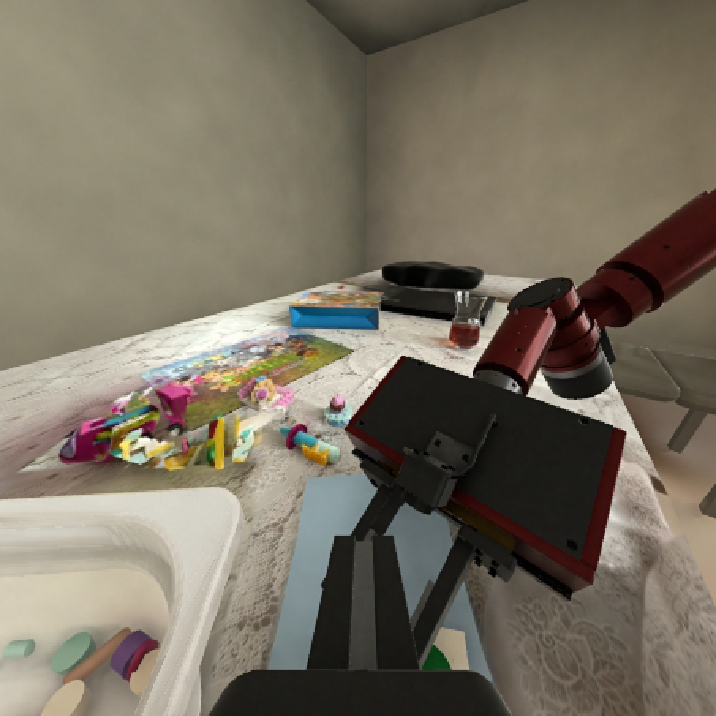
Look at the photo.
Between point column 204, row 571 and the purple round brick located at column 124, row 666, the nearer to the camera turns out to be point column 204, row 571.
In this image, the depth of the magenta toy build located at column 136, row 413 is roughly 32 cm.
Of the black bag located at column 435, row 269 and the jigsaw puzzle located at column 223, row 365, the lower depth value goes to the jigsaw puzzle.
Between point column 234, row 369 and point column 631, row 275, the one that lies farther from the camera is point column 234, row 369.
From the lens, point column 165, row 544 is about 13 cm away.
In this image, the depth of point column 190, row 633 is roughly 10 cm.
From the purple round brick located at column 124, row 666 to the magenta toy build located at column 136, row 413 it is 23 cm.
